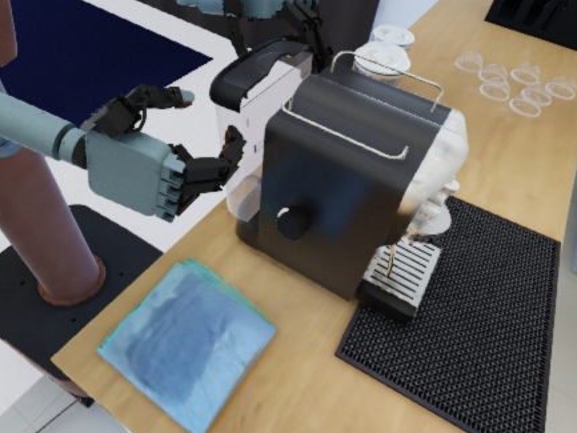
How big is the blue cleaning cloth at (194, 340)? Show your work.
Real span ≈ 19.6 cm
Endpoints: (146, 396), (237, 290)
Span in the image = sqrt((237 - 146)^2 + (396 - 290)^2) = 140 px
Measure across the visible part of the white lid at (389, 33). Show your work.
Real span ≈ 10.8 cm
Endpoints: (374, 29), (414, 40)
Span in the image = sqrt((414 - 374)^2 + (40 - 29)^2) = 41 px
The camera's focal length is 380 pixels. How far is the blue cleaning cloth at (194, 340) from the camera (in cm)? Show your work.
Depth = focal length * real span / span in the image = 380 * 19.6 / 140 = 53.2 cm
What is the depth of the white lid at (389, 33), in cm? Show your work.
Depth = focal length * real span / span in the image = 380 * 10.8 / 41 = 100.1 cm
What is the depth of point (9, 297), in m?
1.15
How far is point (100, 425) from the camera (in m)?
1.20
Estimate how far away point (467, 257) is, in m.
0.71
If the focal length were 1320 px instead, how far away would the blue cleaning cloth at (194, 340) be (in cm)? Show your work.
Depth = focal length * real span / span in the image = 1320 * 19.6 / 140 = 184.8 cm
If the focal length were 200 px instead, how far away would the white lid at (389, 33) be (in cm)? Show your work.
Depth = focal length * real span / span in the image = 200 * 10.8 / 41 = 52.7 cm
